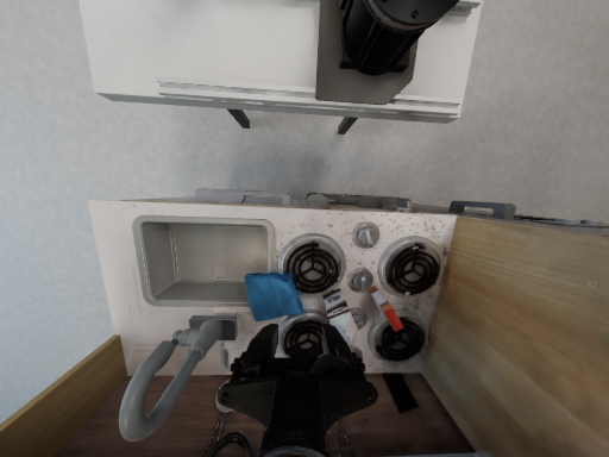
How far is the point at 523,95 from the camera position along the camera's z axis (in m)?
0.873

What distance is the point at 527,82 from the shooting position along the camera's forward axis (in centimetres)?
86.2

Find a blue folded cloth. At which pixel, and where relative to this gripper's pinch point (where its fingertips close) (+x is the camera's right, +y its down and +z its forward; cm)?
[265, 300], offset (-7.3, 3.7, 17.9)

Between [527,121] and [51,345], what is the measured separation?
2.886 metres

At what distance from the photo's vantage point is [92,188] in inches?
34.39

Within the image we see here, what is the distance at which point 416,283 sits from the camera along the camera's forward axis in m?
0.355

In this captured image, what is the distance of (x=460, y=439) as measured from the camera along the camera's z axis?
12.26 inches

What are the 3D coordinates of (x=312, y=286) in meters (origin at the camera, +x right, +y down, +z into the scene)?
(0.015, 0.113, 0.349)

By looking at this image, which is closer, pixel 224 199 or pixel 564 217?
pixel 224 199

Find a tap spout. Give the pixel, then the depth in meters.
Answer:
(135, 421), 0.182 meters

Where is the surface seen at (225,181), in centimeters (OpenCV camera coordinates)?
(-39.9, -23.7, 89.4)

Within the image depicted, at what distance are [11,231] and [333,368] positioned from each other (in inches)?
66.65

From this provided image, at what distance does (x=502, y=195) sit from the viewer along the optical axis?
0.971 meters

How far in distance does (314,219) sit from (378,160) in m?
0.748

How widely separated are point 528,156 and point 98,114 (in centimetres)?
213.3

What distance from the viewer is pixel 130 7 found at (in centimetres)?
23.2

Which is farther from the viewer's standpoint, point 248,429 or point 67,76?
point 67,76

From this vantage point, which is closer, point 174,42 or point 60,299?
point 174,42

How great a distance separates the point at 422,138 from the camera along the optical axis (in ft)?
2.930
